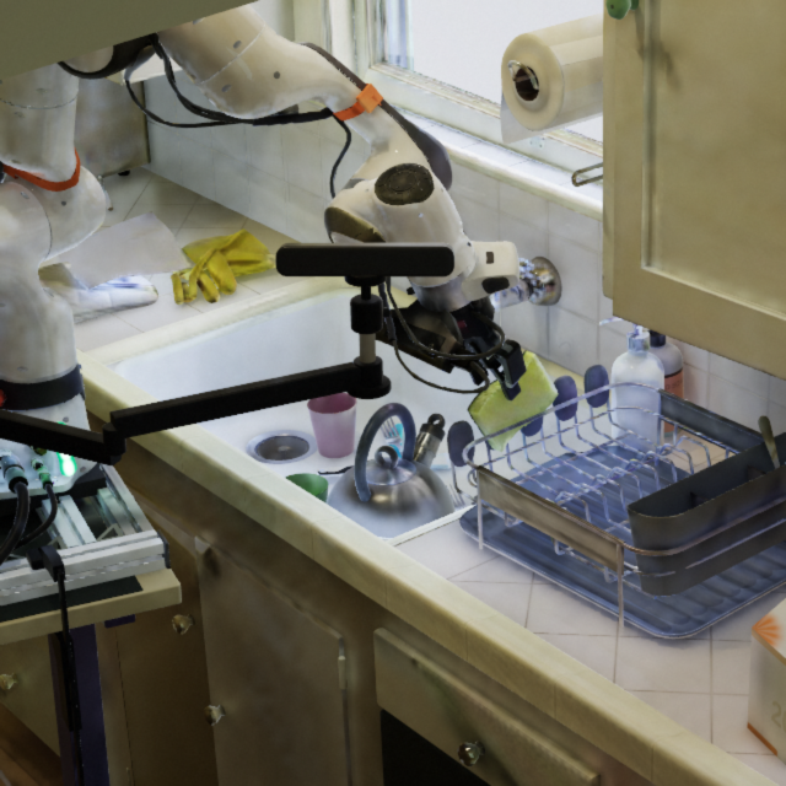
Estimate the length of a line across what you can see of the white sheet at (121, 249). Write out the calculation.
Physical size ~ 18.6 cm
Edges: (66, 261), (175, 238)
Size in the image = sqrt((175 - 66)**2 + (261 - 238)**2) = 111 px
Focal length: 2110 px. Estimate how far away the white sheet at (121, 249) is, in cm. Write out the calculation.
Distance = focal length * physical size / size in the image = 2110 * 18.6 / 111 = 353.6 cm
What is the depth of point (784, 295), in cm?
224.9
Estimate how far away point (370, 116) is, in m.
2.516
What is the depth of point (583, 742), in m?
2.373
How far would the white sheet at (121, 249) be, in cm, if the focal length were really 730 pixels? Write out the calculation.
Distance = focal length * physical size / size in the image = 730 * 18.6 / 111 = 122.3 cm
